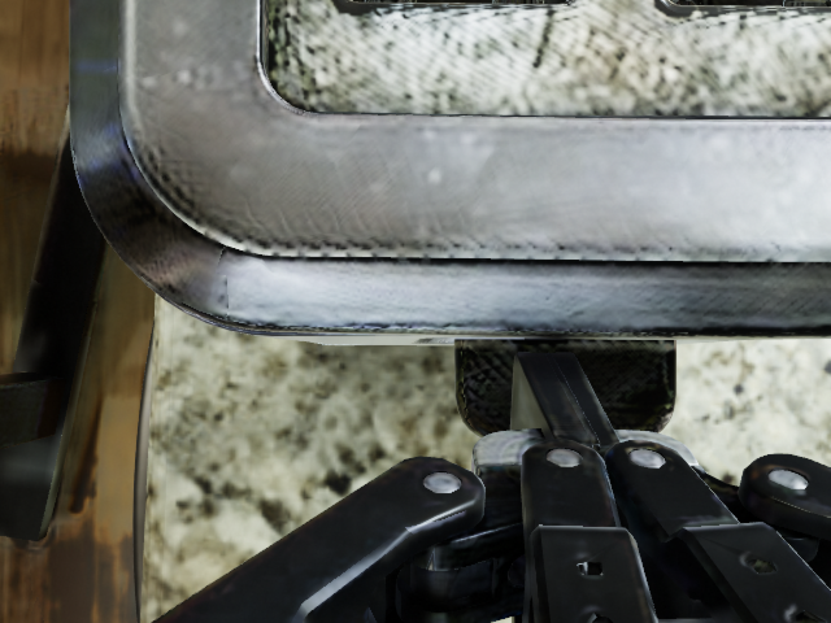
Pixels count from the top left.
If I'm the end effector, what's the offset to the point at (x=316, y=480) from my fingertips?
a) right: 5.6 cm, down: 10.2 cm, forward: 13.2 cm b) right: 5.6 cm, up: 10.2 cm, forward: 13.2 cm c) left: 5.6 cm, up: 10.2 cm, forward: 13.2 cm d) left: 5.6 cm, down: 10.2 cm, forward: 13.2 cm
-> d)
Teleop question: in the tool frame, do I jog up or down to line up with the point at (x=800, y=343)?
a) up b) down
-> b)
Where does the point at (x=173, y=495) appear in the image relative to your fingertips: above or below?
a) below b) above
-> a)
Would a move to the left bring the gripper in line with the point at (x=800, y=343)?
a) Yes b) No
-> b)
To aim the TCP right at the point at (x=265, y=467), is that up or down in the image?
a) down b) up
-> a)
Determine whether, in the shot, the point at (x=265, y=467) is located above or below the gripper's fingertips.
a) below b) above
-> a)
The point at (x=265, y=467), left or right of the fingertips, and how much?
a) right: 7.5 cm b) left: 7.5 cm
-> b)
